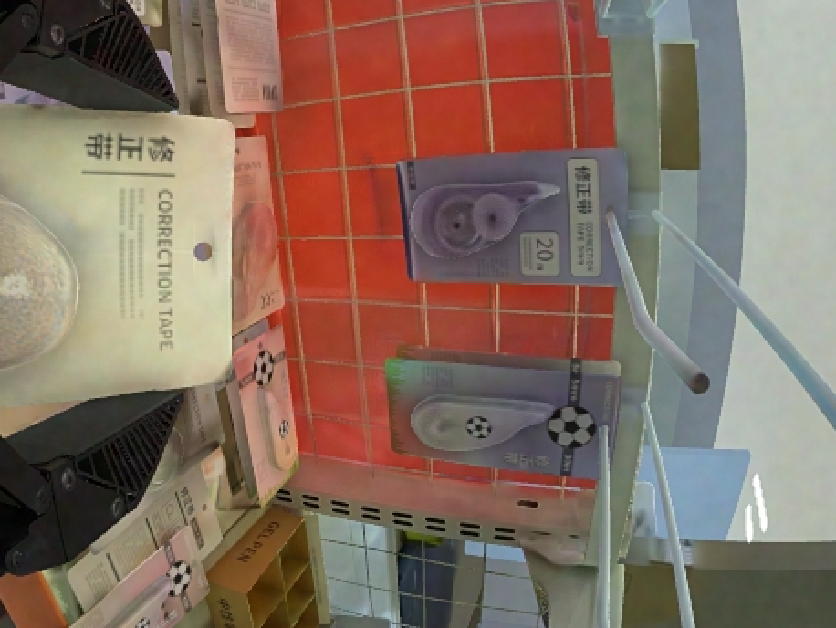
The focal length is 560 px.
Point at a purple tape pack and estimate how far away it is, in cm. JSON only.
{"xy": [515, 203], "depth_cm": 33.0}
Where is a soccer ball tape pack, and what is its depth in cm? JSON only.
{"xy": [548, 411], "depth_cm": 33.9}
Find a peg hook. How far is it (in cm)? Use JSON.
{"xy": [610, 20], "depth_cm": 29.7}
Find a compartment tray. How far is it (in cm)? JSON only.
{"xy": [274, 621], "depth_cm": 53.5}
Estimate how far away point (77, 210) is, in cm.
16.1
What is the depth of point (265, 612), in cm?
49.3
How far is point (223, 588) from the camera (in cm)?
45.4
